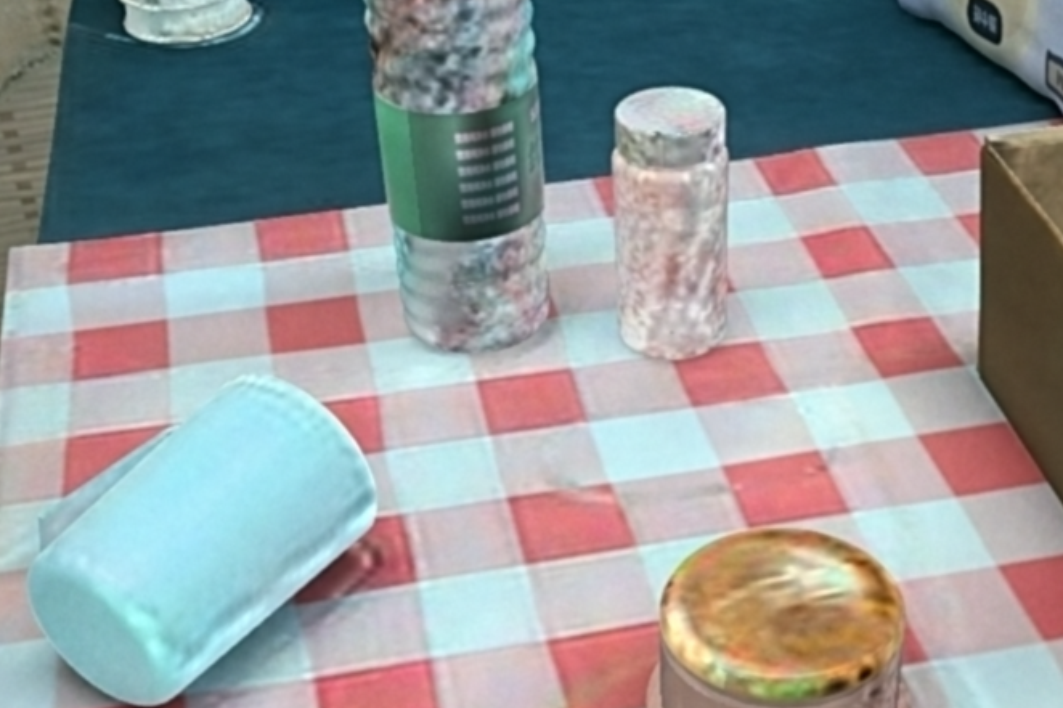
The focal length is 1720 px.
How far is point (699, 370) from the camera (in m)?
0.713
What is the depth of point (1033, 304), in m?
0.619
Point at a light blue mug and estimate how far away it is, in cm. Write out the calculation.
Location: (140, 591)
Edge pixels: (56, 649), (330, 414)
Size in pixels = √((330 - 56)² + (649 - 414)²) = 361 px
True size ≈ 11.8 cm
Distance = focal length × true size / size in pixels = 1720 × 11.8 / 361 = 56.2 cm
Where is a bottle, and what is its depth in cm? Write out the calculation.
Location: (448, 215)
Edge pixels: (378, 138), (540, 123)
Size in pixels = √((540 - 378)² + (138 - 123)²) = 163 px
True size ≈ 6.4 cm
Distance = focal length × true size / size in pixels = 1720 × 6.4 / 163 = 67.5 cm
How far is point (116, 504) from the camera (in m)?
0.548
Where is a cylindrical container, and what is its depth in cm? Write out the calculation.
Location: (672, 249)
Edge pixels: (615, 254), (727, 252)
Size in pixels = √((727 - 615)² + (254 - 252)²) = 112 px
True size ≈ 4.6 cm
Distance = focal length × true size / size in pixels = 1720 × 4.6 / 112 = 70.6 cm
